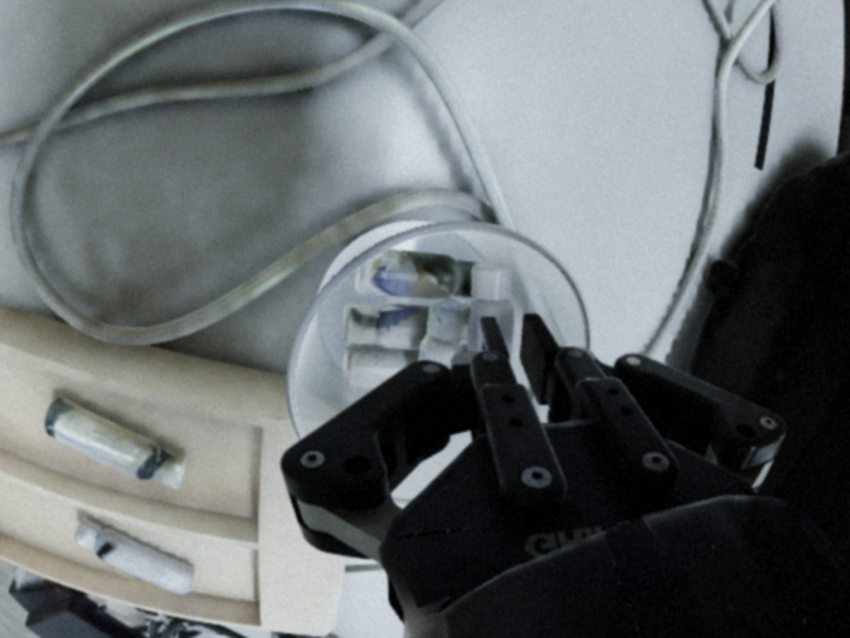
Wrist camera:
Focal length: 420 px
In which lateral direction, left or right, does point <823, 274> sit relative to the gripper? Right.
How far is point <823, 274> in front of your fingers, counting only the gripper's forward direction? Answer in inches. Around 1.2 in.
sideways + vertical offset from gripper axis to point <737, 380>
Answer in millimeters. Right: 166 mm, down: 54 mm.
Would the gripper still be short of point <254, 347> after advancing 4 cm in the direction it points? Nope.
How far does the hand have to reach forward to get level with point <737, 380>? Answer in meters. Around 0.033 m.
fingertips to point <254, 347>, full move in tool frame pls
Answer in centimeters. Left: 12.1 cm, down: 1.3 cm, forward: 2.2 cm.
